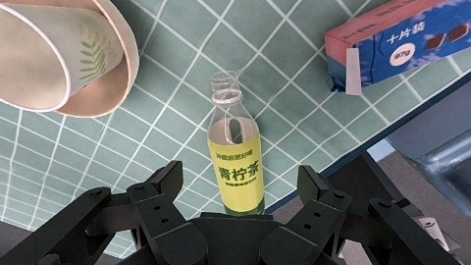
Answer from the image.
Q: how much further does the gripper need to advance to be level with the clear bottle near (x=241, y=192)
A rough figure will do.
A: 7 cm
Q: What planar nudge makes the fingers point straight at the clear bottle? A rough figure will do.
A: right 0 cm, down 6 cm
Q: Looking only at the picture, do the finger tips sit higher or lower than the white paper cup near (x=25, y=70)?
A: lower
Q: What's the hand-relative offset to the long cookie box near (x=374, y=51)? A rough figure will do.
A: right 10 cm, up 9 cm, forward 1 cm
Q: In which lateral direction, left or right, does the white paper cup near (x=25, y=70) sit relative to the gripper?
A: left
